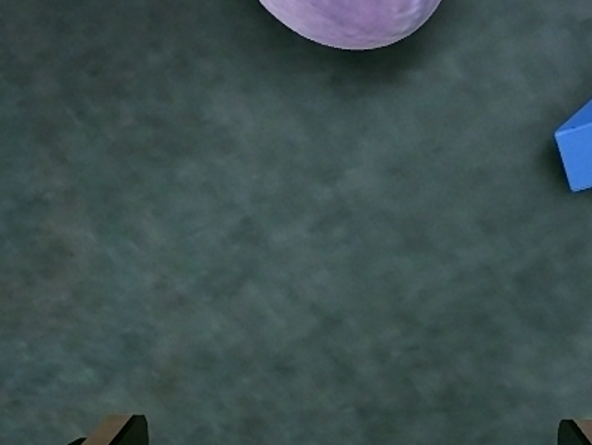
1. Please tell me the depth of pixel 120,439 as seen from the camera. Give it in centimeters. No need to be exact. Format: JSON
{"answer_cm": 13}
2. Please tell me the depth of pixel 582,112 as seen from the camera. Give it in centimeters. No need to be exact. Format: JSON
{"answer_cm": 22}
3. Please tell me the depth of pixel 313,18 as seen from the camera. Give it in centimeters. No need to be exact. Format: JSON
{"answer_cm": 19}
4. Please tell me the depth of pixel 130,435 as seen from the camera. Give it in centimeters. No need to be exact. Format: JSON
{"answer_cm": 13}
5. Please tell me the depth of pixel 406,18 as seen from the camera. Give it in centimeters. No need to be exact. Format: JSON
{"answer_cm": 19}
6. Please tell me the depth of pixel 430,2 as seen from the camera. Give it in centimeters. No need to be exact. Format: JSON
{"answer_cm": 19}
